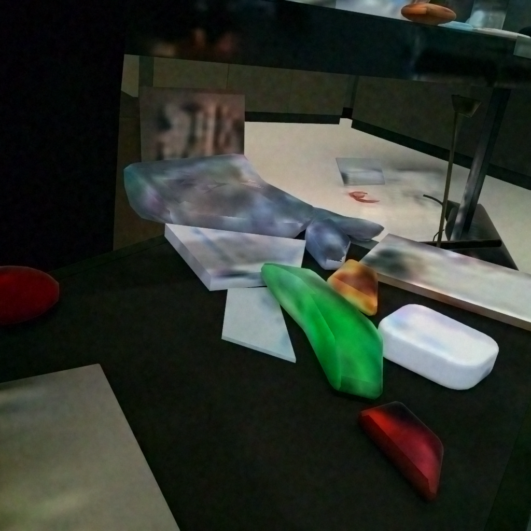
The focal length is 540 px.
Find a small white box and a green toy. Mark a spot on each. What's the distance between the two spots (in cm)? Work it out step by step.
Small white box: at (420, 328), depth ~ 24.8 cm
Green toy: at (355, 359), depth ~ 21.3 cm
Offset in the image plane ~ 3.7 cm
Depth offset = 24.8 - 21.3 = 3.5 cm
Distance = sqrt(offset in the image plane**2 + depth offset**2) = sqrt(3.7**2 + 3.5**2) = 5.1 cm
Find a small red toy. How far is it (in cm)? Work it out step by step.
Pixel: (423, 446)
Edge pixels: (377, 406), (439, 477)
Apparent size = sqrt((439 - 377)**2 + (477 - 406)**2) = 94 px
Real size ~ 3.3 cm
Distance from the camera = focal length * real size / apparent size = 540 * 3.3 / 94 = 19.0 cm
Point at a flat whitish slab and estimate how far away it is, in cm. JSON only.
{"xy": [483, 282], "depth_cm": 32.8}
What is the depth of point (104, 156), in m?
0.349
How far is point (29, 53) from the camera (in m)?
0.294
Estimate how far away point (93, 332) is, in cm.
23.9
